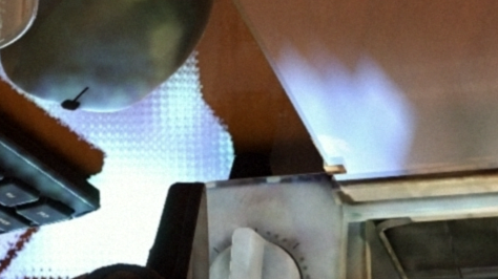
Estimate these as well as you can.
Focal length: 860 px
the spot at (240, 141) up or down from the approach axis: Down.
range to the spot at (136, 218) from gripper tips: 0.290 meters.
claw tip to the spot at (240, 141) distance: 0.190 meters.
